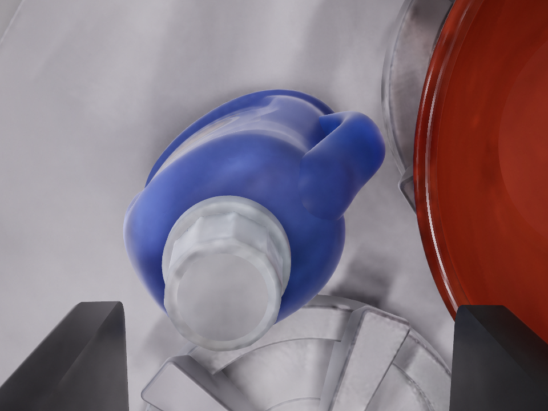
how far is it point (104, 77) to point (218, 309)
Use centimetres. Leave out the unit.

14.0

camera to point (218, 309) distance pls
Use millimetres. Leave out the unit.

101

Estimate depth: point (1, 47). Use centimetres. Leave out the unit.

21.3

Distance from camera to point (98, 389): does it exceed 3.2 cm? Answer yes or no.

Yes

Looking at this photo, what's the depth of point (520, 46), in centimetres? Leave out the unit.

18.9

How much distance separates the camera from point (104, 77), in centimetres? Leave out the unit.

21.6

